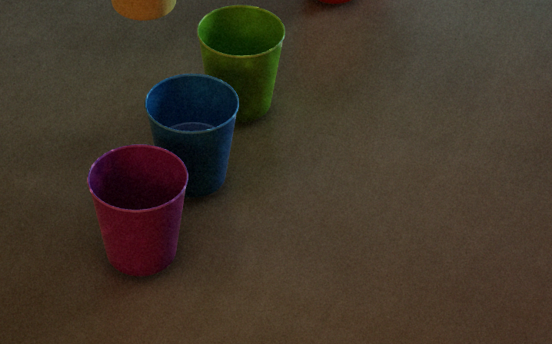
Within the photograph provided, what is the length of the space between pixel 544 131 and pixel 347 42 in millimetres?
212

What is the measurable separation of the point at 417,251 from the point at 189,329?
199 mm

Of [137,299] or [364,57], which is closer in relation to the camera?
[137,299]

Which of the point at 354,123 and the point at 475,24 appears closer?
the point at 354,123

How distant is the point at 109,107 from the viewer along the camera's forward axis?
125.5 cm

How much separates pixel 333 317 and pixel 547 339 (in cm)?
16.2

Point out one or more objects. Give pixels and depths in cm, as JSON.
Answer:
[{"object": "blue plastic cup", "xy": [185, 119], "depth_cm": 118.4}, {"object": "green plastic cup", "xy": [247, 62], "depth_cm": 118.7}]

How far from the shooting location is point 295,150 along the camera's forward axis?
3.996 ft

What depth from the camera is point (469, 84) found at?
4.251ft

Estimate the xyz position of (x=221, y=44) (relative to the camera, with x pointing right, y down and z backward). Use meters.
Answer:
(-0.048, -0.113, -1.253)

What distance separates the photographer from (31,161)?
3.930 ft

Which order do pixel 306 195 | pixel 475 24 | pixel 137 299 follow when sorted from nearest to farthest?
1. pixel 137 299
2. pixel 306 195
3. pixel 475 24

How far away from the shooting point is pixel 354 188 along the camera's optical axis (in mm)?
1183

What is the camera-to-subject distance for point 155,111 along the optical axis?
3.802 ft

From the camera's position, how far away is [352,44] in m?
1.337

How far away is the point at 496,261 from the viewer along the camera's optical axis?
1.123 metres

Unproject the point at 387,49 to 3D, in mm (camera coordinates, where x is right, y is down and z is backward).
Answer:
(106, -116, -1332)

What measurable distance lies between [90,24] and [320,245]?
0.364m
